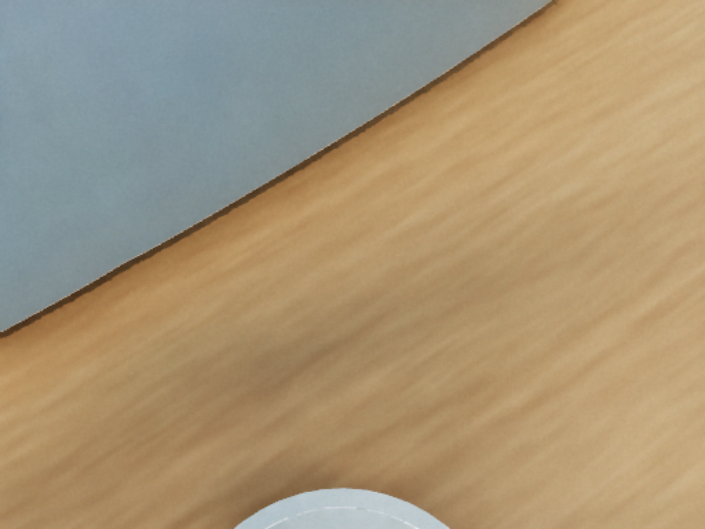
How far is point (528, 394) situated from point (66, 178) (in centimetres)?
11.6

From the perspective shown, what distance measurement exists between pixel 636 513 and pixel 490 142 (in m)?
0.102

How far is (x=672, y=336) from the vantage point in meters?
0.203

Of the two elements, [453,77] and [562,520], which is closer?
[562,520]

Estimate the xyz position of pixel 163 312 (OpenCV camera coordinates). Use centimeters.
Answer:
(-4.7, 1.2, 20.4)

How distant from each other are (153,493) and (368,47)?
0.369 ft

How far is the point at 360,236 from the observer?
213mm

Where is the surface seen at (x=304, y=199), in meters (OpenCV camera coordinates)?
(-0.013, -0.017, 0.217)

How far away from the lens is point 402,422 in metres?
0.194

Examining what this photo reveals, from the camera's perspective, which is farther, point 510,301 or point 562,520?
point 510,301

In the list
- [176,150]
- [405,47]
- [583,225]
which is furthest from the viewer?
[583,225]

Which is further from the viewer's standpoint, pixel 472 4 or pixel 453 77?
pixel 453 77

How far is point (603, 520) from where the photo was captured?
0.185 meters

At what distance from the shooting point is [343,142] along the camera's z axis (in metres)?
0.224

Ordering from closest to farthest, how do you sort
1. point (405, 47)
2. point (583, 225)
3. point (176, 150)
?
point (176, 150), point (405, 47), point (583, 225)

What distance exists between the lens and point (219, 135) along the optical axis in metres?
0.174

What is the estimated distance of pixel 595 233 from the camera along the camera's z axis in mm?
214

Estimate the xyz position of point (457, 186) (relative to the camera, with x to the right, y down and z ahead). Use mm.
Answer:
(28, -21, 219)

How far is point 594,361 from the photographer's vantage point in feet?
0.657

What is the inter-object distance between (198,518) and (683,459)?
0.371ft

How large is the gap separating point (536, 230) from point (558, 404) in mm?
46

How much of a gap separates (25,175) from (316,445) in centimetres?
8.9

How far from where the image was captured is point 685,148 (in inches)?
8.84
